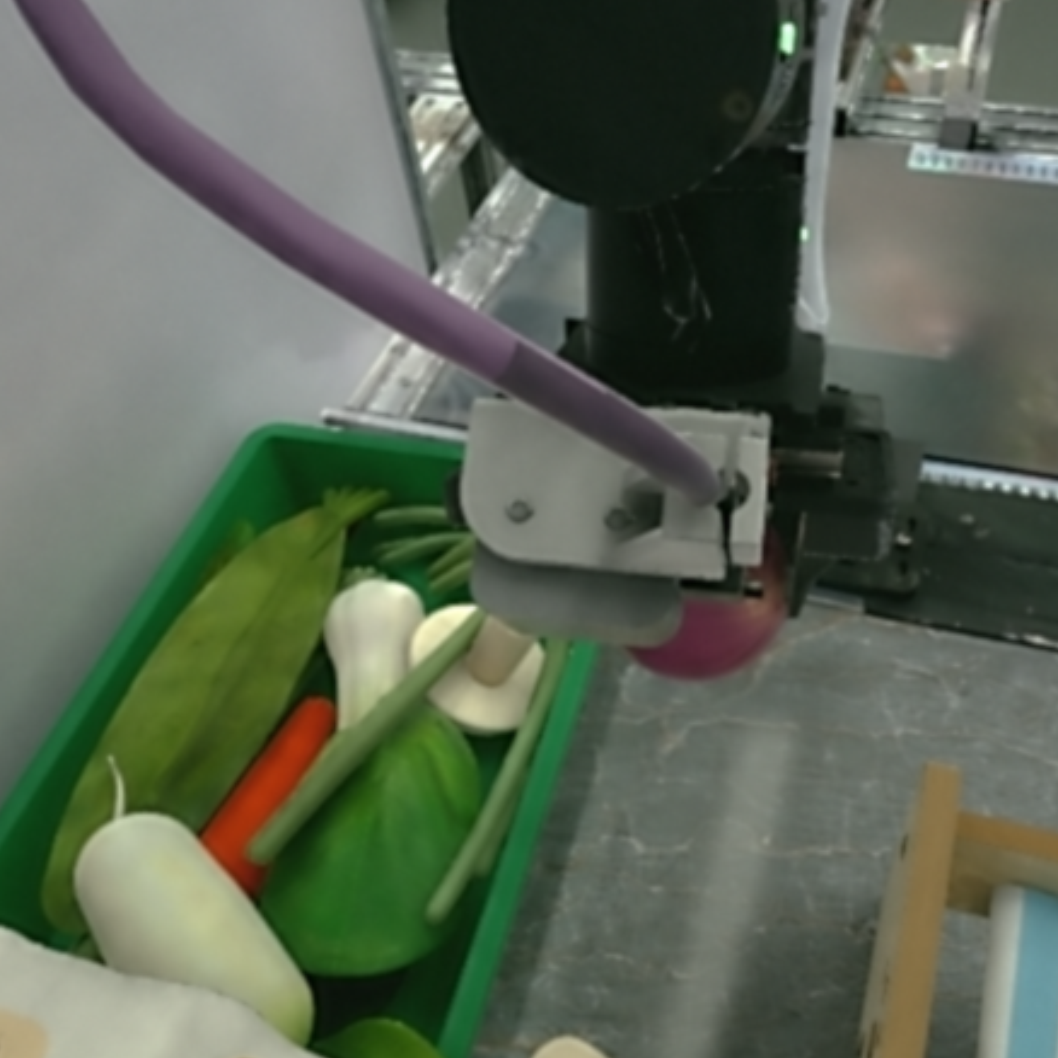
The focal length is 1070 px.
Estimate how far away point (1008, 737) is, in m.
0.56
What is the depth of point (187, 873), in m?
0.44
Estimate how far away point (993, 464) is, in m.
0.68
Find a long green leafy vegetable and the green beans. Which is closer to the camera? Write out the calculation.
Long green leafy vegetable: pixel (269, 612), depth ~ 56.2 cm
Green beans: pixel (370, 723), depth ~ 49.9 cm
Depths: 49.9 < 56.2
Answer: green beans
